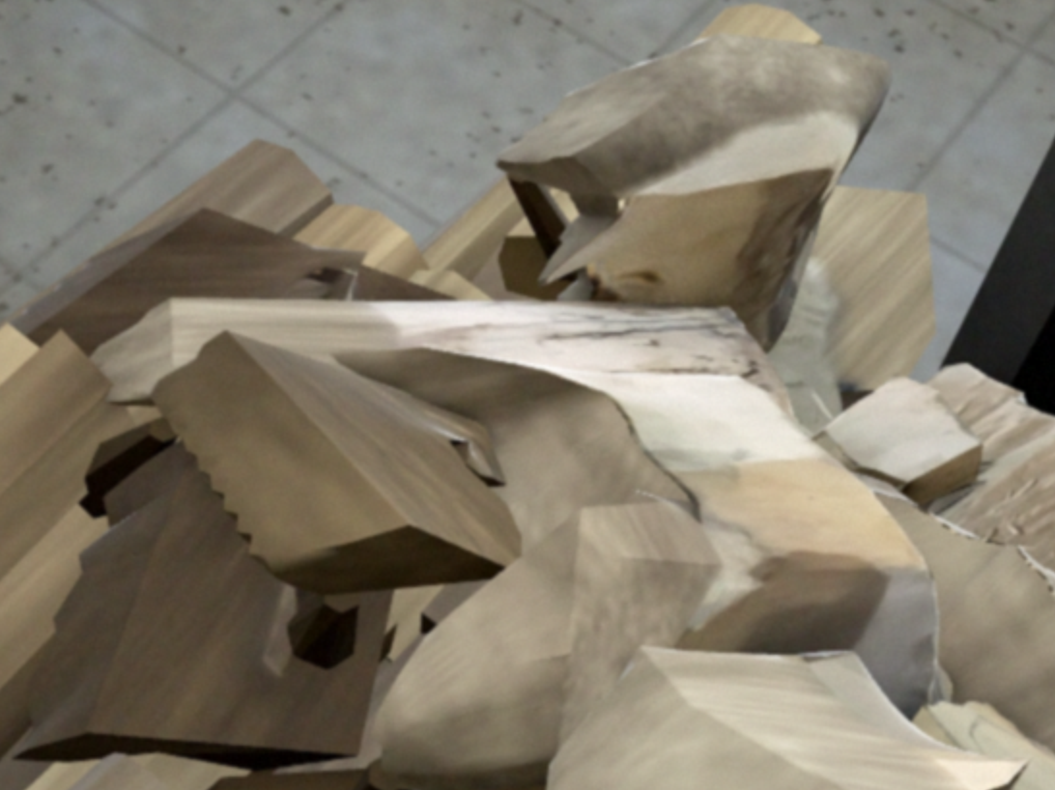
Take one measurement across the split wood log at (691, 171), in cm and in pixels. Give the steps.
True size: about 26.9 cm
Endpoints: (531, 129), (824, 206)
Apparent size = sqrt((824 - 531)^2 + (206 - 129)^2) = 303 px
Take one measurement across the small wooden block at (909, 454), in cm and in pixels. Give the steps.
True size: about 9.2 cm
Endpoints: (861, 399), (944, 494)
Apparent size = sqrt((944 - 861)^2 + (494 - 399)^2) = 126 px
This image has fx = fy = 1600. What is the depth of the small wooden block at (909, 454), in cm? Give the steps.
Depth = focal length * true size / apparent size = 1600 * 9.2 / 126 = 116.8 cm
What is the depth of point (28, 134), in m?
2.265
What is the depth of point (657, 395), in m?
1.169
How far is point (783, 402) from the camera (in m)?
1.276
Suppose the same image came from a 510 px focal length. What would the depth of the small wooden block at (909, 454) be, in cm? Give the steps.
Depth = focal length * true size / apparent size = 510 * 9.2 / 126 = 37.2 cm
